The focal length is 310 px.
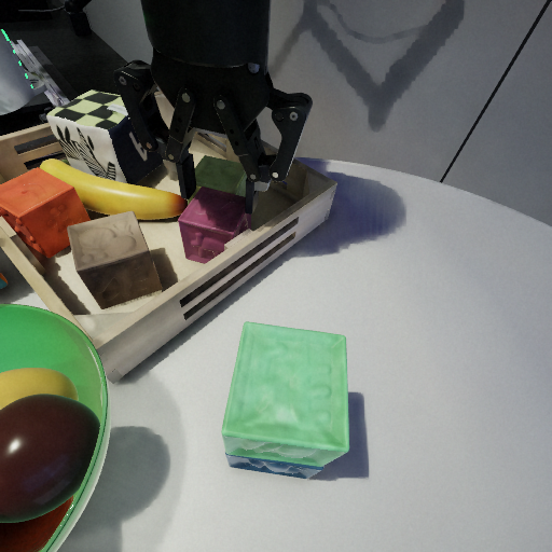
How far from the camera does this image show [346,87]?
889 mm

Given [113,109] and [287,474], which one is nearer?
[287,474]

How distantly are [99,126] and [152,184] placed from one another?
0.087 meters

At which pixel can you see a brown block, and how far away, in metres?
(101,250), 0.248 metres

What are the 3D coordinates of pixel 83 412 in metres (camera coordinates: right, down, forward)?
(-0.096, 0.068, 0.153)

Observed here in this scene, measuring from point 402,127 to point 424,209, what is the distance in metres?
0.525

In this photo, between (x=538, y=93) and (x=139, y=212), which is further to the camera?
(x=538, y=93)

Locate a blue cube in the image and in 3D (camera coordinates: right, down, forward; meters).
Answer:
(294, 471), at (0.012, 0.124, 0.196)

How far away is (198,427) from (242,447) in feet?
0.239

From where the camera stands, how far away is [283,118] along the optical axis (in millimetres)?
211

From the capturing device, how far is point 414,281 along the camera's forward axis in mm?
326

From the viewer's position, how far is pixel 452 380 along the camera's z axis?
26.2 centimetres

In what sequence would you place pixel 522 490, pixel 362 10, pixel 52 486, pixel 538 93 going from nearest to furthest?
pixel 52 486 → pixel 522 490 → pixel 538 93 → pixel 362 10

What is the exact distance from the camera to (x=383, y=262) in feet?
1.114

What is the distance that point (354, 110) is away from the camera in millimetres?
903

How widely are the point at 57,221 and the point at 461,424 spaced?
1.291 ft

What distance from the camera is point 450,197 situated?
42.6 centimetres

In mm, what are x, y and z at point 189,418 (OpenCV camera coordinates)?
(-64, 105, 226)

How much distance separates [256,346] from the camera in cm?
15.4
